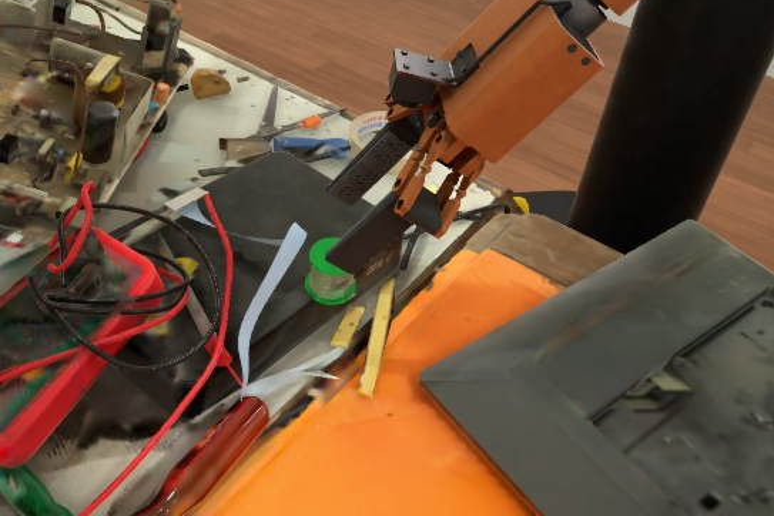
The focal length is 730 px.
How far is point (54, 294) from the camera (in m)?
0.418
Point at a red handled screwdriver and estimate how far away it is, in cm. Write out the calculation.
Position in the image: (227, 439)
Edges: (188, 450), (220, 480)
Size in the image = √((220 - 188)² + (480 - 450)²) = 44 px
Physical size ≈ 2.4 cm
Depth = focal length · physical size / size in the image = 730 · 2.4 / 44 = 39.8 cm
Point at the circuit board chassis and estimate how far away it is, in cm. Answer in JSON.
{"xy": [49, 86], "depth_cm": 63.5}
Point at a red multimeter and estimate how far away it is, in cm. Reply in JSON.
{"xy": [87, 297], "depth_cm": 41.7}
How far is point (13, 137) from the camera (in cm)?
56.0
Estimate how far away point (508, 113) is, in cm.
38.6
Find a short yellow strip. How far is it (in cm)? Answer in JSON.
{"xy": [344, 342], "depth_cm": 50.5}
